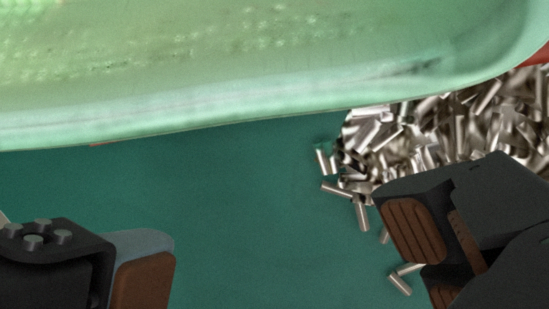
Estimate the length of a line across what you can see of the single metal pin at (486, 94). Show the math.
Physical span: about 1.7 cm
Endpoints: (473, 112), (498, 80)
Apparent span = sqrt((498 - 473)^2 + (112 - 80)^2) = 41 px
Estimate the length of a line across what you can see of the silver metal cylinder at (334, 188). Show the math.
Physical span: about 1.7 cm
Endpoints: (320, 184), (353, 194)
Apparent span = sqrt((353 - 320)^2 + (194 - 184)^2) = 34 px
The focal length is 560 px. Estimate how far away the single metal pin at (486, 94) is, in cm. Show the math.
Distance from the camera = focal length * physical span / apparent span = 560 * 1.7 / 41 = 23.2 cm
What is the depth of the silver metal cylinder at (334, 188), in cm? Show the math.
Distance from the camera = focal length * physical span / apparent span = 560 * 1.7 / 34 = 28.0 cm
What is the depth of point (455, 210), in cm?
11.2
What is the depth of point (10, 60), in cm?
21.1
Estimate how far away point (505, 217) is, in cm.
9.4
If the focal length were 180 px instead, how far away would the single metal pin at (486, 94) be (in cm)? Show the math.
Distance from the camera = focal length * physical span / apparent span = 180 * 1.7 / 41 = 7.5 cm
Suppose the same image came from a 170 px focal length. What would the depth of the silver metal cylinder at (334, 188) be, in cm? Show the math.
Distance from the camera = focal length * physical span / apparent span = 170 * 1.7 / 34 = 8.5 cm
